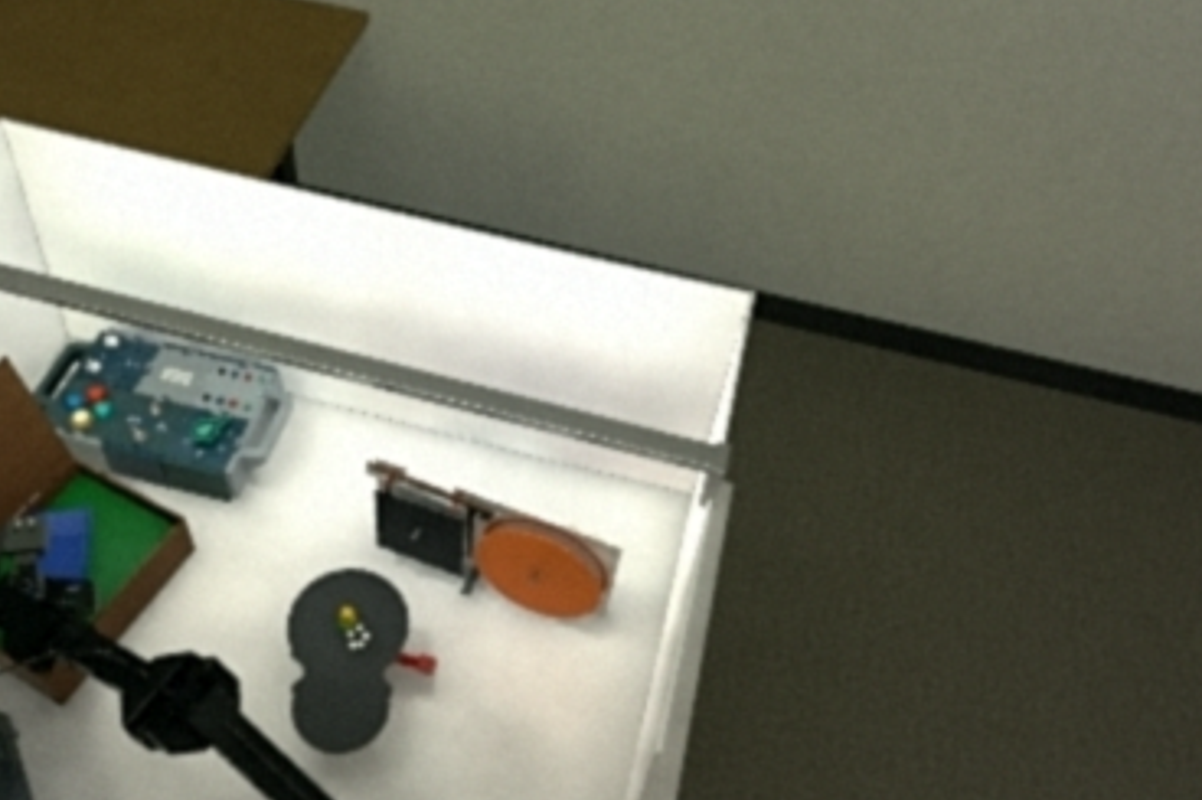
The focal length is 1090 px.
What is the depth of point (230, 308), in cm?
173.4
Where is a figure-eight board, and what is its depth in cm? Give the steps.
Position in the image: (360, 690)
Opposite edges: (347, 568), (347, 753)
Span in pixels = 753 - 568 = 185 px
True span ≈ 25.3 cm
Depth = focal length · true span / span in pixels = 1090 · 25.3 / 185 = 149.1 cm
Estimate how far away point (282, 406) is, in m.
1.735
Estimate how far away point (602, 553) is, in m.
1.488
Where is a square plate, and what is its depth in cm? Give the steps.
Position in the image: (393, 517)
Opposite edges: (375, 517), (463, 549)
Span in pixels = √((463 - 375)² + (549 - 517)²) = 94 px
True span ≈ 13.8 cm
Depth = focal length · true span / span in pixels = 1090 · 13.8 / 94 = 160.0 cm
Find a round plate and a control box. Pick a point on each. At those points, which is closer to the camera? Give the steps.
Round plate: at (527, 553), depth ≈ 151.0 cm
Control box: at (171, 445), depth ≈ 168.3 cm
Compare the depths: 151.0 < 168.3
Closer: round plate
